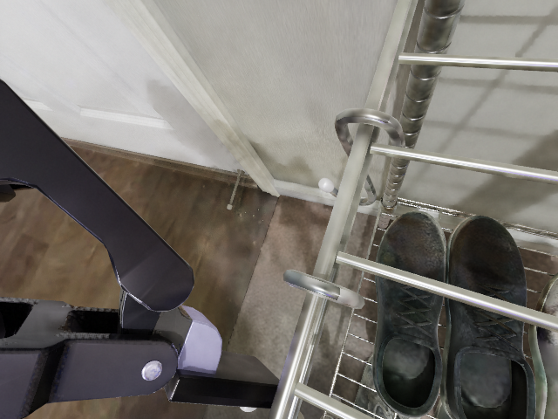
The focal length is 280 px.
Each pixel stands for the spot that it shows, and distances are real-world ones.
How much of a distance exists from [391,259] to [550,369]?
0.717 feet

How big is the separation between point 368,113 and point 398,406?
1.260ft

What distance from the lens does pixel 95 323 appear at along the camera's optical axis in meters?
0.075

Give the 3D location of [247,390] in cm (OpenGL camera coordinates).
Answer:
(-0.9, -5.1, -7.9)

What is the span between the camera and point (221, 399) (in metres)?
0.075

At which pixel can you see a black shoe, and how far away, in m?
(414, 379), 0.380 m

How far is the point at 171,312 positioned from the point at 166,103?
50.2 cm

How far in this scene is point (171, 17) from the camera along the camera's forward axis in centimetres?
29.2

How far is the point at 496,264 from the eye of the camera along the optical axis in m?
0.370

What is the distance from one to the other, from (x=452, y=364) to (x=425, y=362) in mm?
37

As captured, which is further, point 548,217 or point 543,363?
point 548,217

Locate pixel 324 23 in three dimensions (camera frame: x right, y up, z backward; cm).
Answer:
(4.0, 16.2, -24.3)

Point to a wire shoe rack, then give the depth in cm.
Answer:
(346, 208), 7.1 cm

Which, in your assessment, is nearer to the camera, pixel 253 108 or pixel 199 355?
pixel 199 355

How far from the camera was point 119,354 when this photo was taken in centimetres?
6.1

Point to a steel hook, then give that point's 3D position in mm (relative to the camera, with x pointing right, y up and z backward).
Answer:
[325,292], at (10, -18, -61)

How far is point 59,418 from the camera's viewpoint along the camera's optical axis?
0.701 metres

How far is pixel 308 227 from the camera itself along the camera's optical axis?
67.9 cm

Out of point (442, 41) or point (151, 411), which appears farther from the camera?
point (151, 411)

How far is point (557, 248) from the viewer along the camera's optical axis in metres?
0.494
